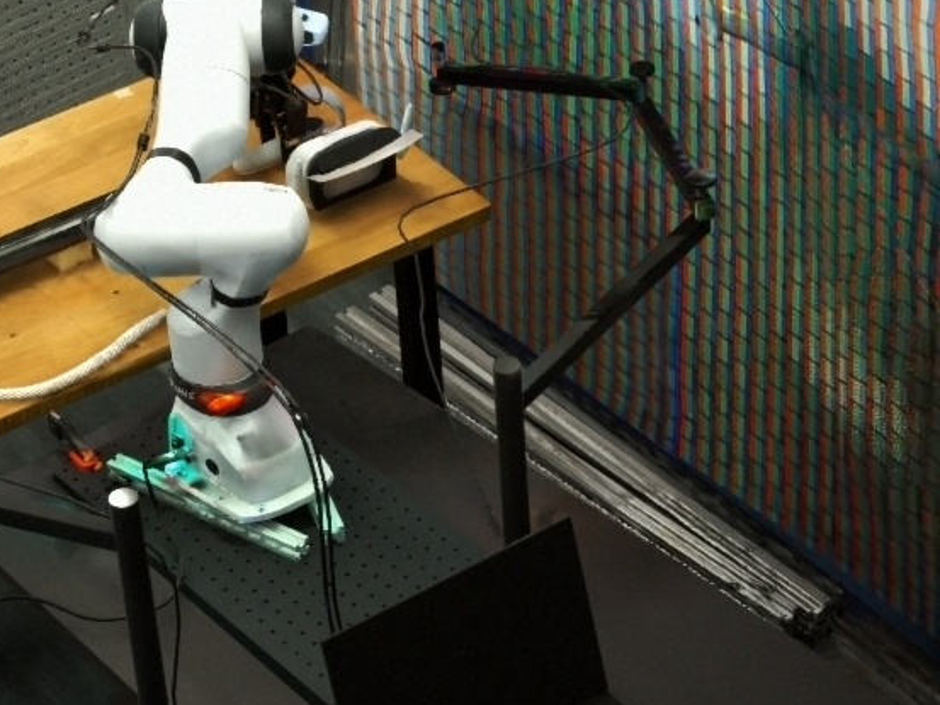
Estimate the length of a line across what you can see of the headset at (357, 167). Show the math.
Actual span ≈ 9.3 cm
Opposite edges: (342, 129), (366, 189)
Span in pixels = √((366 − 342)² + (189 − 129)²) = 65 px
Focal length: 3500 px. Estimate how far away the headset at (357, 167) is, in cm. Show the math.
Depth = focal length × actual span / span in pixels = 3500 × 9.3 / 65 = 500.8 cm
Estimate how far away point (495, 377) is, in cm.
410.7
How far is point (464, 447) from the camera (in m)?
4.44
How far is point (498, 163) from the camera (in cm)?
543.3
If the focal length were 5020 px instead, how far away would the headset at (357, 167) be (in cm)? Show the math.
Depth = focal length × actual span / span in pixels = 5020 × 9.3 / 65 = 718.2 cm
